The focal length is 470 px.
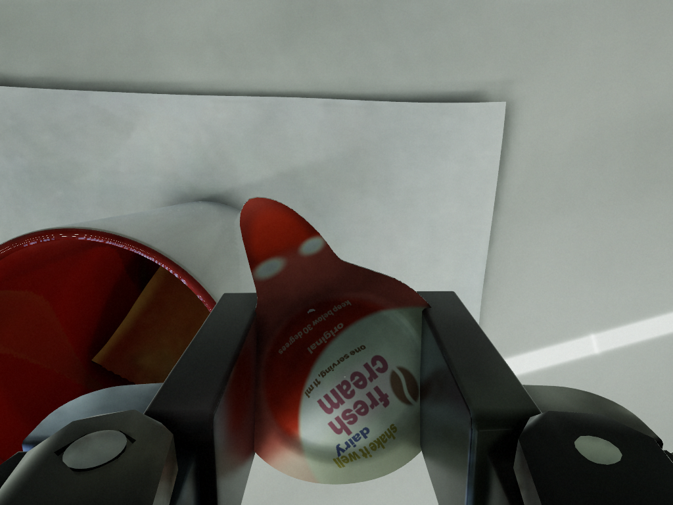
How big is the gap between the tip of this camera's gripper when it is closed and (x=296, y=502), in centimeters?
23.0

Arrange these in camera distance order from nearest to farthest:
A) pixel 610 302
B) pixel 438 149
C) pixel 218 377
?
1. pixel 218 377
2. pixel 438 149
3. pixel 610 302

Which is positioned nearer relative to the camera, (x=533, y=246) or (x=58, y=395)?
(x=58, y=395)

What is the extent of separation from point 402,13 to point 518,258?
0.426ft

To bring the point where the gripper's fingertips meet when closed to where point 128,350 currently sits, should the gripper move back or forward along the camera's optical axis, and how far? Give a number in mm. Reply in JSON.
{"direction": "forward", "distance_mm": 109}

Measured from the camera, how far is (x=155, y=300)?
0.20m

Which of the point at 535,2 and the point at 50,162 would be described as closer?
the point at 535,2

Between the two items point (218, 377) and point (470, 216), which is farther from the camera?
point (470, 216)

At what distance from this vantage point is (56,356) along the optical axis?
17.6 cm

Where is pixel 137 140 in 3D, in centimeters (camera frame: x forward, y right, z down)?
(22.9, -9.7, -5.4)

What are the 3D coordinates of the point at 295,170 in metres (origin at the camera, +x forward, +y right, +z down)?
(0.229, -0.020, -0.040)

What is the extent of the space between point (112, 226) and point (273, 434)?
3.41 inches

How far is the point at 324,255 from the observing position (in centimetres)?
7.2

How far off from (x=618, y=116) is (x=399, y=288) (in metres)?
0.20

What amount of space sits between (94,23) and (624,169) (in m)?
0.26

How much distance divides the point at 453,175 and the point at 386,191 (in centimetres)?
3.2

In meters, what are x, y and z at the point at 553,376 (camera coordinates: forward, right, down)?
(0.250, 0.115, 0.066)

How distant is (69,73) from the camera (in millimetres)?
228

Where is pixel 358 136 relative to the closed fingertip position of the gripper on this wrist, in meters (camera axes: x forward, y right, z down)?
(0.137, 0.010, -0.071)

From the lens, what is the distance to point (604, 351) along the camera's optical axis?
0.24 m

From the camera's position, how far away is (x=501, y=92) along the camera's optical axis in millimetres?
220

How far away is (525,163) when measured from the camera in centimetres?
22.7

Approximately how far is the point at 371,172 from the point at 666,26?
147 mm

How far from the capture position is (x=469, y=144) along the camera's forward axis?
0.22 meters

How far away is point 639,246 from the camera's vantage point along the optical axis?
233mm

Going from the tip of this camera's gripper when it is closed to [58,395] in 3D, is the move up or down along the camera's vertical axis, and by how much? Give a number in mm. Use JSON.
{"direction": "down", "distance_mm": 35}

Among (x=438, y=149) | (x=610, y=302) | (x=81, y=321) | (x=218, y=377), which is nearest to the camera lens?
(x=218, y=377)
